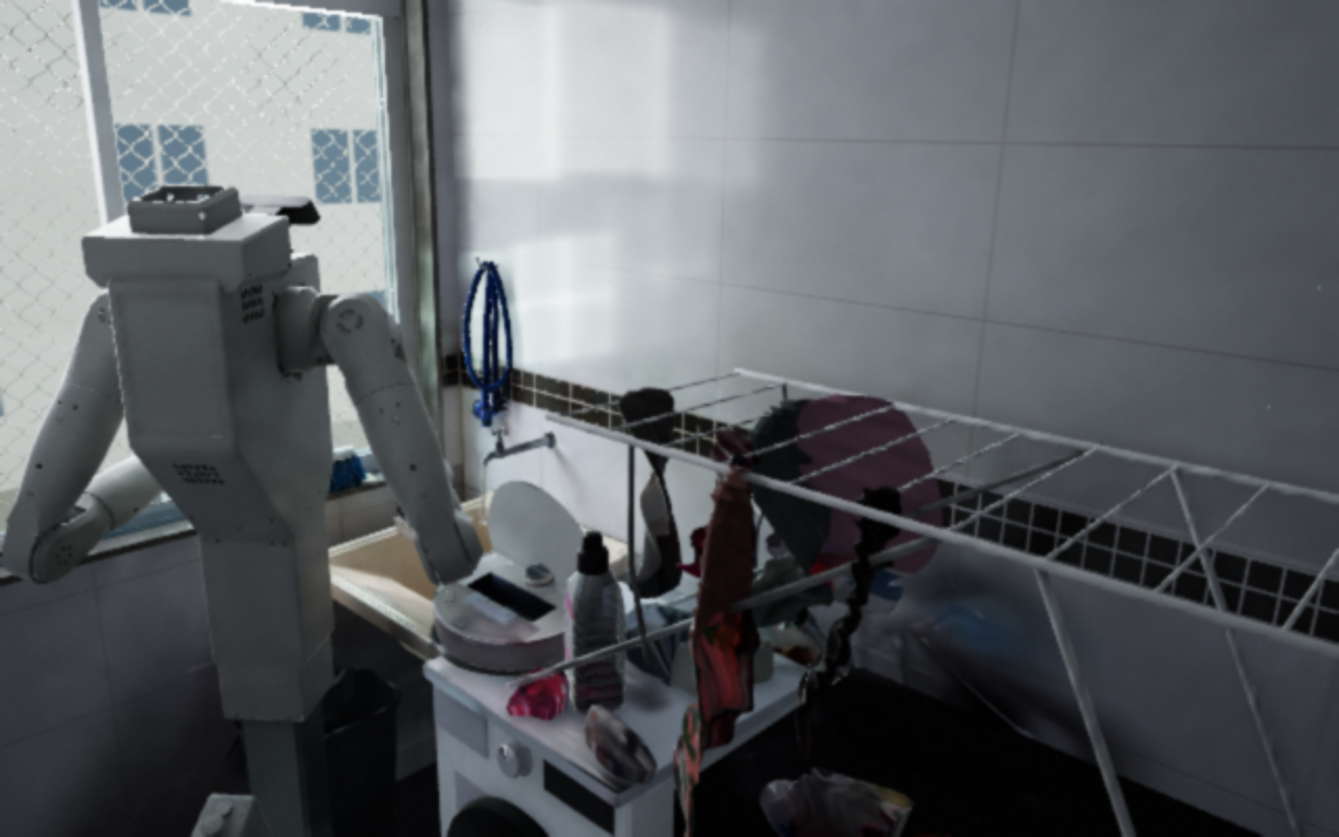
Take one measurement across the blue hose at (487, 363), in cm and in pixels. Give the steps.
Actual span ≈ 43.8 cm
Endpoints: (487, 262), (487, 426)
Apparent span = 426 - 262 = 164 px
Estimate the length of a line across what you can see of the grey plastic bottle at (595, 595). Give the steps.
Actual span ≈ 10.8 cm
Endpoints: (564, 595), (622, 595)
Apparent span = 622 - 564 = 58 px
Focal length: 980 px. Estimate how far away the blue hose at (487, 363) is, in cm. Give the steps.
Distance = focal length × actual span / apparent span = 980 × 43.8 / 164 = 261.7 cm
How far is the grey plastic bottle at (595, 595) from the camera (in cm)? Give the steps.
Distance = focal length × actual span / apparent span = 980 × 10.8 / 58 = 182.5 cm
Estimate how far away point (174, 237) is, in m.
1.52
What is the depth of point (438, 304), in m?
2.68
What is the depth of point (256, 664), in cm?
188.9
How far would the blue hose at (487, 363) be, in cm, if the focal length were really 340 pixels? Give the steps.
Distance = focal length × actual span / apparent span = 340 × 43.8 / 164 = 90.8 cm
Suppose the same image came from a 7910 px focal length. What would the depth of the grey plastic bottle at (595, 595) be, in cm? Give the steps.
Distance = focal length × actual span / apparent span = 7910 × 10.8 / 58 = 1472.9 cm
